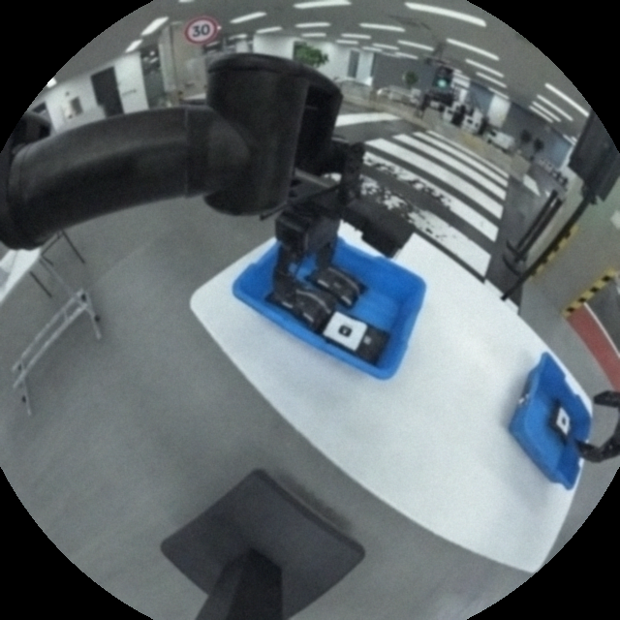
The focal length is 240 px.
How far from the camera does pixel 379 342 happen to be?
426mm

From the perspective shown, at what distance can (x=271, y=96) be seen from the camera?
0.106 meters

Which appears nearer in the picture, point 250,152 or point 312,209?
point 250,152

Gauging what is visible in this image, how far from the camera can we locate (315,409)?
38.3cm

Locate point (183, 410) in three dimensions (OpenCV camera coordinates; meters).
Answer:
(-0.638, 0.506, 1.018)

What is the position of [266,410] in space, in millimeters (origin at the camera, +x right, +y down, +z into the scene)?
(-207, 480, 1065)

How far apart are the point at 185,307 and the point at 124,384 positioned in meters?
0.606

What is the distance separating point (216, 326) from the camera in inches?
17.74

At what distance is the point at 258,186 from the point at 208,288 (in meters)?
0.394

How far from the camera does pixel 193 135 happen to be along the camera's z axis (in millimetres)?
105

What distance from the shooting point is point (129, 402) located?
3.243 ft

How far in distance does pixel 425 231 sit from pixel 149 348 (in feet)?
7.437

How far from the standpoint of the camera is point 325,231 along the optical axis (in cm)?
29.5

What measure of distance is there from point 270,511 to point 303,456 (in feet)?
1.192

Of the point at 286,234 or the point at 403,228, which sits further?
the point at 286,234

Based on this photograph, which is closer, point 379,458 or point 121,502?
point 379,458

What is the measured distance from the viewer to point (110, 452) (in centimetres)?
81.8

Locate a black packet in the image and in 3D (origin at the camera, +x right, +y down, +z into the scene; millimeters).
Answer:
(557, 418), at (632, 278, 325)

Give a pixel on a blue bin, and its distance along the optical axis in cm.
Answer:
[530, 402], 31.2 cm
